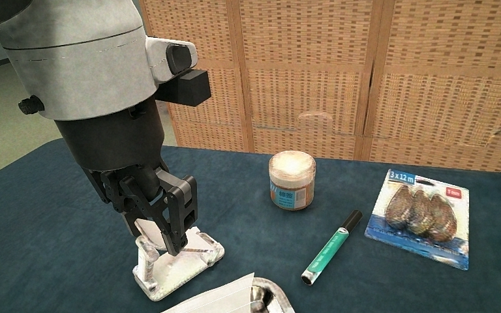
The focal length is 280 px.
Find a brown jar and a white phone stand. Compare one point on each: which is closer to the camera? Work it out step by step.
Brown jar: at (299, 194), depth ≈ 44.1 cm
White phone stand: at (160, 285), depth ≈ 36.2 cm
Comparison: 36.2 < 44.1
Closer to the camera: white phone stand
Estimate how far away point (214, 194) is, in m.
0.511
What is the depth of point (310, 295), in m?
0.342
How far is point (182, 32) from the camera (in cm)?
119.8
